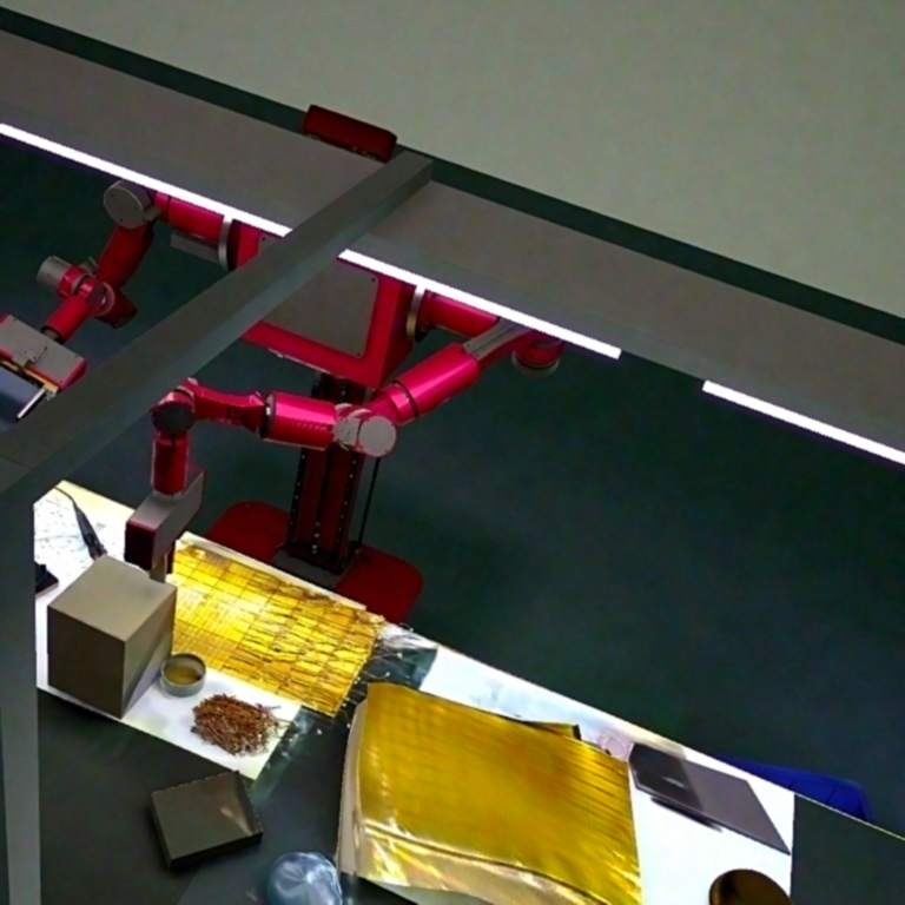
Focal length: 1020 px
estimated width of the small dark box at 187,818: 13 centimetres
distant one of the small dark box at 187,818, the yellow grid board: the yellow grid board
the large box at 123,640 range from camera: 147 centimetres
